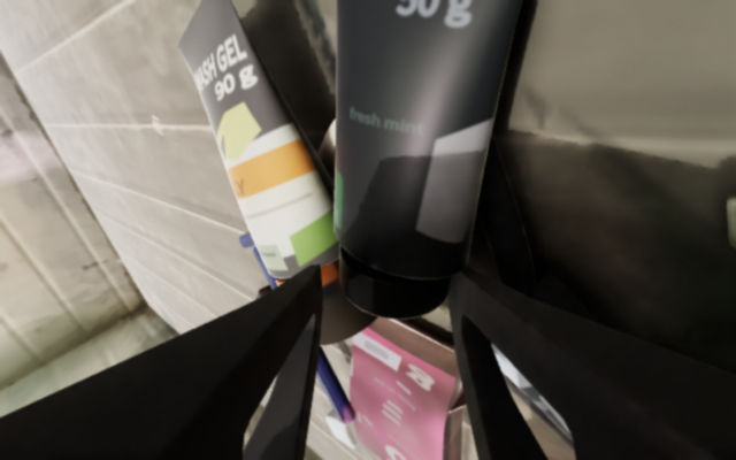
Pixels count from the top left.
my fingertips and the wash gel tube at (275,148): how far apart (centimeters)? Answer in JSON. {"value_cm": 5.1}
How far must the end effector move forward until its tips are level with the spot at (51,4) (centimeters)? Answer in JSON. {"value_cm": 22.8}
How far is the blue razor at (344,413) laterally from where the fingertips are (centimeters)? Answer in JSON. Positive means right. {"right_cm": -1.8}
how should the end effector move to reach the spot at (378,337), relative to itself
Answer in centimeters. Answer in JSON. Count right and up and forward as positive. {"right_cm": -0.1, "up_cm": -4.7, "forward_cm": 2.7}
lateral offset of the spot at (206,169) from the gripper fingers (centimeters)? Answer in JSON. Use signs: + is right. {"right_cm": -10.2}
